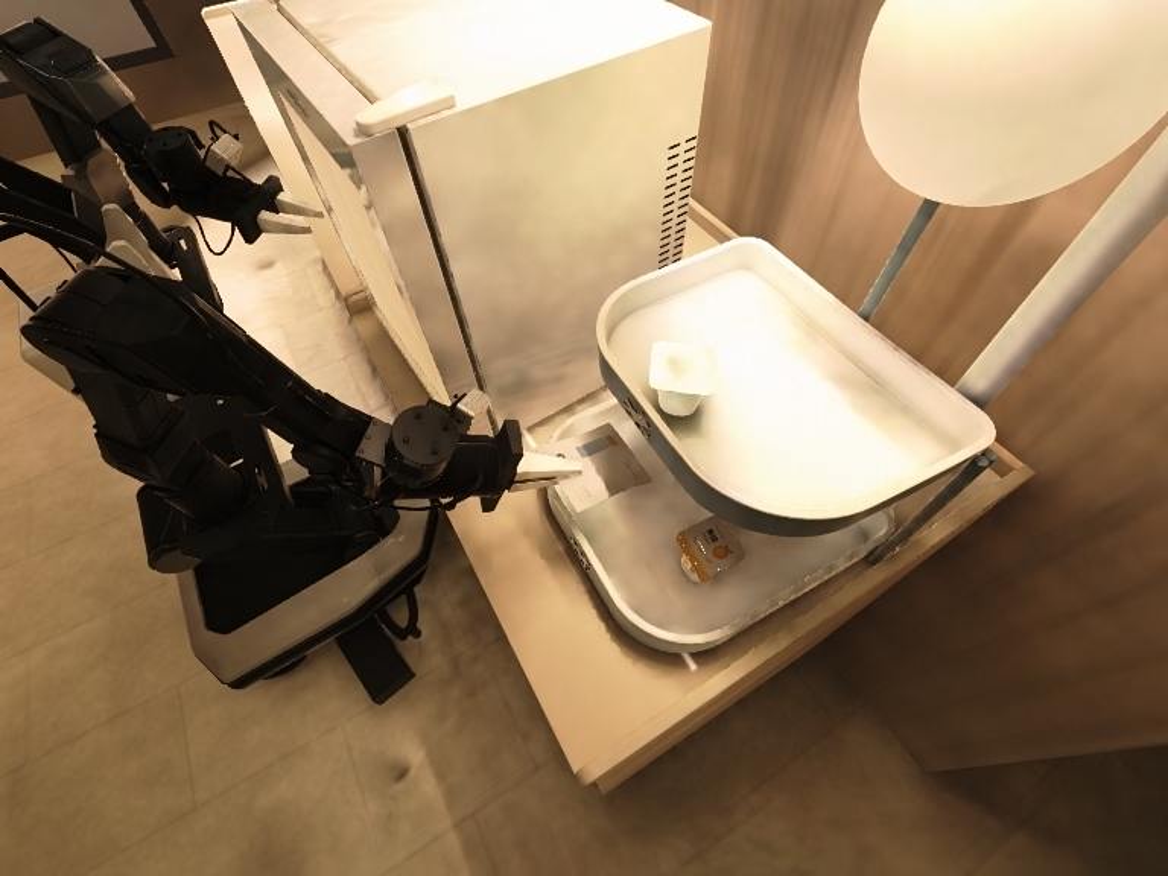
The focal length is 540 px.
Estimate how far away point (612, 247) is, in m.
0.647
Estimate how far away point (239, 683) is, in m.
1.299
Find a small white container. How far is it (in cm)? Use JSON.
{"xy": [692, 379], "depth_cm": 51.8}
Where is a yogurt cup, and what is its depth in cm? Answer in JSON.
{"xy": [721, 551], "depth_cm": 63.2}
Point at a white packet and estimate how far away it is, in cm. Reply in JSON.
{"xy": [596, 457], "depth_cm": 65.4}
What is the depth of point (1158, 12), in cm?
29.5
